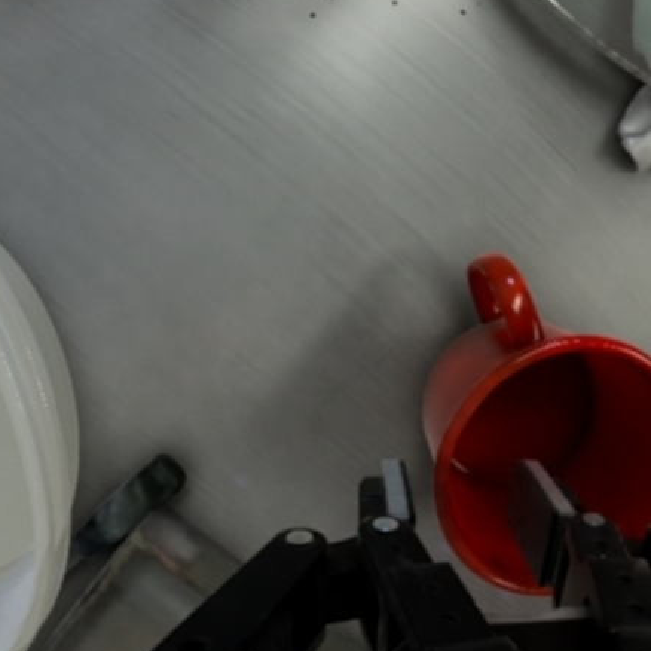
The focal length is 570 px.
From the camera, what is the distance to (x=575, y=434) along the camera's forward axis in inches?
9.43

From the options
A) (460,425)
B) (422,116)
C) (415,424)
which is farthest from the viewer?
(415,424)

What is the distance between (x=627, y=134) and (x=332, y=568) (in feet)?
0.693

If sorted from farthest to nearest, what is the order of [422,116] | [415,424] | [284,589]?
[415,424] > [422,116] > [284,589]

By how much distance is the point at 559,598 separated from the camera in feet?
0.379

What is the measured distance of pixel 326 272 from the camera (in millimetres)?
237

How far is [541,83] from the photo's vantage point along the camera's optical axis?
0.719 ft

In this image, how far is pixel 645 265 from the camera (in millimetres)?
228

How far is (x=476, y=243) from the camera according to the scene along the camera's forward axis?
9.12 inches

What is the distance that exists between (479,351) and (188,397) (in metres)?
0.128

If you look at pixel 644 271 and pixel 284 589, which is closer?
pixel 284 589

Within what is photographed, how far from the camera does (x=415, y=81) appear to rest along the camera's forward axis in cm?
22.2

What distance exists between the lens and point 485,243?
231mm

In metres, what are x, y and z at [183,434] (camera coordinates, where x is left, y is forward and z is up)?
(0.065, 0.251, -0.049)

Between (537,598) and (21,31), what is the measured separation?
383mm

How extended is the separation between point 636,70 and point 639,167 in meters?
0.043

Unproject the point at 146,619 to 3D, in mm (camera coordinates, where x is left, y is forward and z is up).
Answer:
(97, 263, -152)

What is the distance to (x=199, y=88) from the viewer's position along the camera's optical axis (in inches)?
8.92

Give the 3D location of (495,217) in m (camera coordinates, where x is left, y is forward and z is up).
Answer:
(-0.070, 0.229, 0.047)

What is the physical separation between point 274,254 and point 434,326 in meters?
0.073

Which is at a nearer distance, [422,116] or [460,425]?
[460,425]

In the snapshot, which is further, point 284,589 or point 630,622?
point 284,589

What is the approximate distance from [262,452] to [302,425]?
0.89 inches
